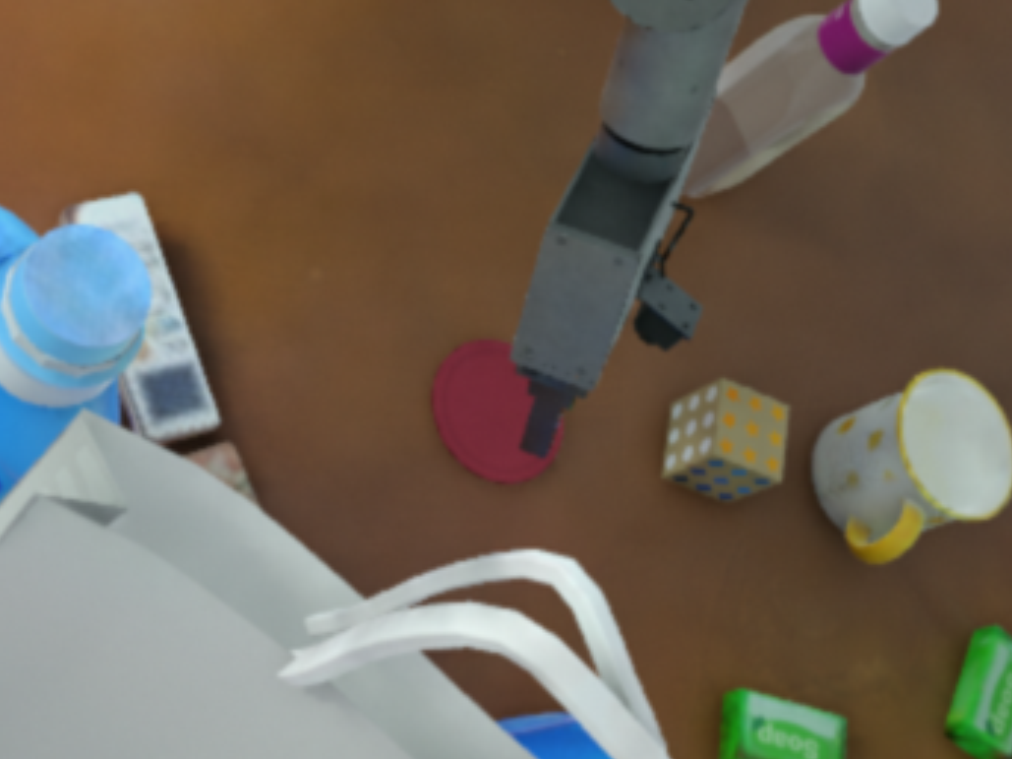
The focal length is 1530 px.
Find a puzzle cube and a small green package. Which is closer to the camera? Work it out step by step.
Puzzle cube: pixel (706, 453), depth ~ 92.0 cm
Small green package: pixel (1007, 683), depth ~ 101.6 cm
Comparison: 92.0 < 101.6
Closer: puzzle cube
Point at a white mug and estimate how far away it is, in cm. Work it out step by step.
Position in the image: (936, 450)
Edges: (825, 510), (1007, 419)
Size in pixels = sqrt((1007 - 825)**2 + (510 - 419)**2) = 203 px
Physical size ~ 12.6 cm
Depth = focal length * physical size / size in pixels = 1530 * 12.6 / 203 = 95.0 cm
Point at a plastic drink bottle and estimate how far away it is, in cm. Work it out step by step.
Position in the image: (759, 107)
Edges: (743, 50), (803, 138)
Size in pixels = sqrt((803 - 743)**2 + (138 - 50)**2) = 107 px
Physical size ~ 6.8 cm
Depth = focal length * physical size / size in pixels = 1530 * 6.8 / 107 = 97.2 cm
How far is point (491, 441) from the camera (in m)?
0.908
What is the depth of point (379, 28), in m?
0.951
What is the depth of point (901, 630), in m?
1.015
